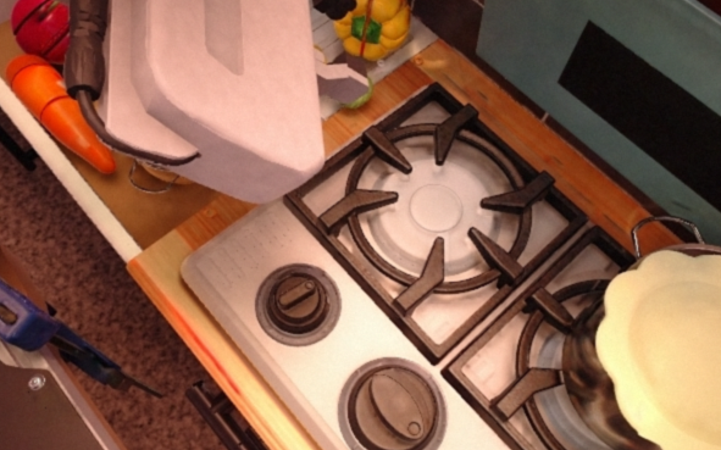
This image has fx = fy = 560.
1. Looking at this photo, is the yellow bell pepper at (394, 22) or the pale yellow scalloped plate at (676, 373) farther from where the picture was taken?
the yellow bell pepper
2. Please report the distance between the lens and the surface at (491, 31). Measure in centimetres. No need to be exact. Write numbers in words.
thirty-three centimetres
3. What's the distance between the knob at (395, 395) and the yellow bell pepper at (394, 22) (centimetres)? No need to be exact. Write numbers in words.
twenty-four centimetres
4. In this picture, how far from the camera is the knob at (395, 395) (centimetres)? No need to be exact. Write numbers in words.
twenty-eight centimetres
